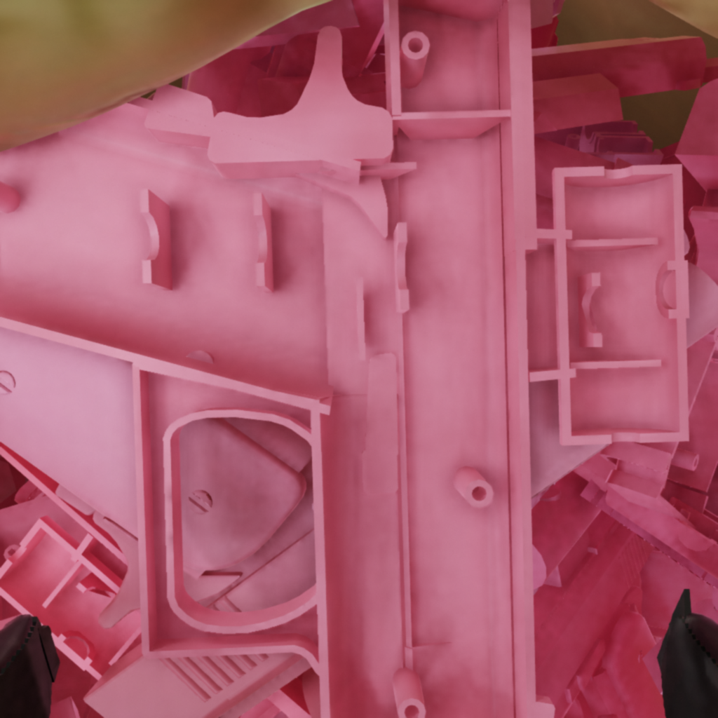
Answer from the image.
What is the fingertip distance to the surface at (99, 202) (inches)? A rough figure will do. 3 in.
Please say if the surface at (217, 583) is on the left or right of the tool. Left!
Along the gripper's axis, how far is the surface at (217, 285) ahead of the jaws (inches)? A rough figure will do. Roughly 2 in ahead of the tips.
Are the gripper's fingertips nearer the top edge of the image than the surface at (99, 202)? No.
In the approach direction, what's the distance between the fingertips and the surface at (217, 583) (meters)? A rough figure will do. 0.03 m ahead.
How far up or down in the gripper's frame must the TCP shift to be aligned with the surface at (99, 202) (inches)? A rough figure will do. Shift 2 in up.
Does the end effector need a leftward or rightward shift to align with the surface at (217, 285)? Going by the photo, left.
